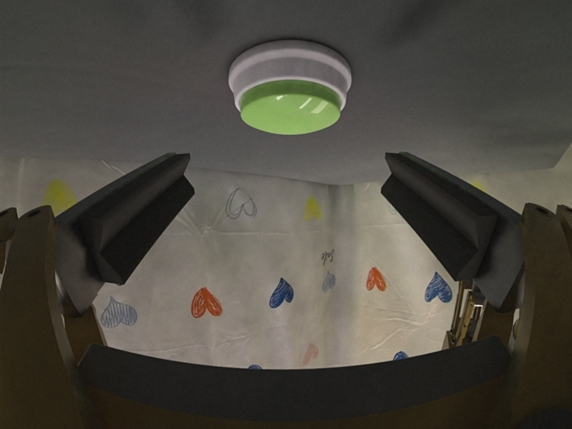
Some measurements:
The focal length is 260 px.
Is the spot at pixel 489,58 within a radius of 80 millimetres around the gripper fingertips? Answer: no
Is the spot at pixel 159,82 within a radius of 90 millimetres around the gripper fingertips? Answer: no
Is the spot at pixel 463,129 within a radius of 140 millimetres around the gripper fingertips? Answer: no
